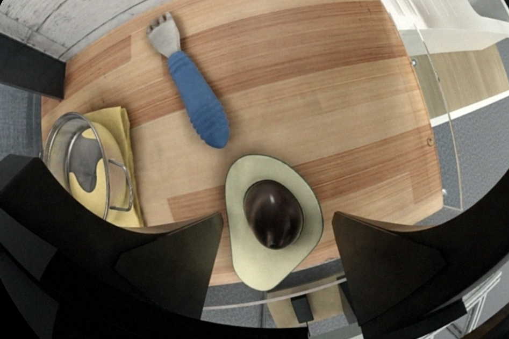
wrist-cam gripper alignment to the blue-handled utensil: 6.4 centimetres to the left, then 7.3 centimetres up.
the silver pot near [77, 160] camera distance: 13.3 centimetres.
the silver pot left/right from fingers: 18.3 centimetres to the left.
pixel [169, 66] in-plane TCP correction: 8.0 centimetres to the left, then 8.2 centimetres up.
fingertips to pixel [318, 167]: 4.5 centimetres.
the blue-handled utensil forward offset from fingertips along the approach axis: 5.6 centimetres.
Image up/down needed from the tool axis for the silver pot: Up.
